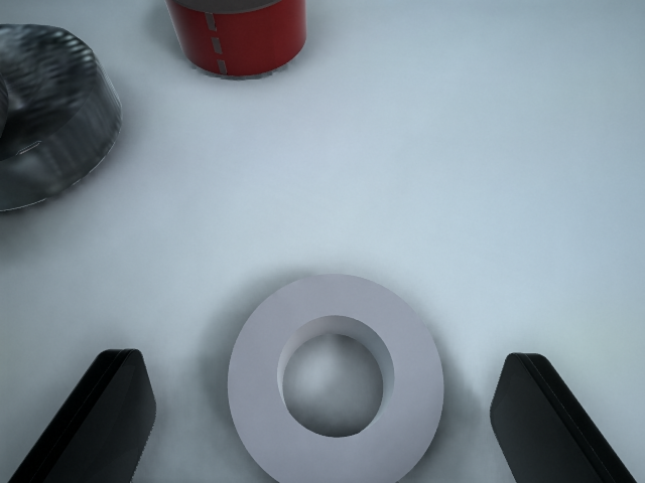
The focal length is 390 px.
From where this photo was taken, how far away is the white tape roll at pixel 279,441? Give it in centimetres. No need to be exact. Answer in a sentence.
The range from the camera to the white tape roll at pixel 279,441 is 8 cm.
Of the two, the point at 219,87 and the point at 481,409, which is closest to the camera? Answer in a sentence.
Comparing the point at 219,87 with the point at 481,409, the nearer to the camera is the point at 481,409.
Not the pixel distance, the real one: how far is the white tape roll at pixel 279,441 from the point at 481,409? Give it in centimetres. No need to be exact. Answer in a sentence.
A straight line from the white tape roll at pixel 279,441 to the point at 481,409 would be 5 cm long.
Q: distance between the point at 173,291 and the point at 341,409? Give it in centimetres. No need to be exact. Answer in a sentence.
distance from the point at 173,291 to the point at 341,409 is roughly 6 cm
